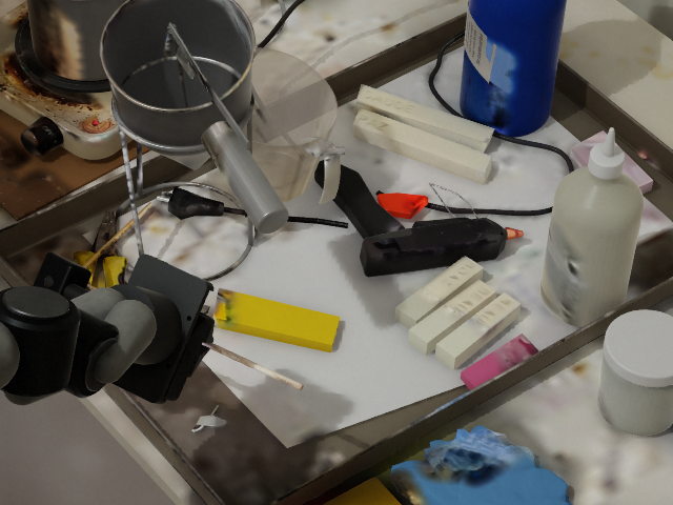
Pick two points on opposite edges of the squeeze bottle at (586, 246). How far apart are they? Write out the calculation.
True span ≈ 7.7 cm
Endpoints: (547, 240), (633, 255)
Span in the image = √((633 - 547)² + (255 - 240)²) = 87 px
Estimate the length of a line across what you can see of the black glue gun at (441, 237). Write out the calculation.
True span ≈ 14.7 cm
Endpoints: (349, 219), (502, 250)
Span in the image = √((502 - 349)² + (250 - 219)²) = 156 px
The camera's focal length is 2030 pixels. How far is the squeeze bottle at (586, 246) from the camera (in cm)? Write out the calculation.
Depth = focal length × true span / span in the image = 2030 × 7.7 / 87 = 179.7 cm
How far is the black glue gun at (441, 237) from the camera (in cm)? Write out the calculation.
Depth = focal length × true span / span in the image = 2030 × 14.7 / 156 = 191.3 cm
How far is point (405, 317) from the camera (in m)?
1.821
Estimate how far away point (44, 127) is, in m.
1.951
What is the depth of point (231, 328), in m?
1.819
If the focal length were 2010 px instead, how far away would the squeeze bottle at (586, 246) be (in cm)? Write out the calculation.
Depth = focal length × true span / span in the image = 2010 × 7.7 / 87 = 177.9 cm
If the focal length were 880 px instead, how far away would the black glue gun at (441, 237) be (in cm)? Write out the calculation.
Depth = focal length × true span / span in the image = 880 × 14.7 / 156 = 82.9 cm
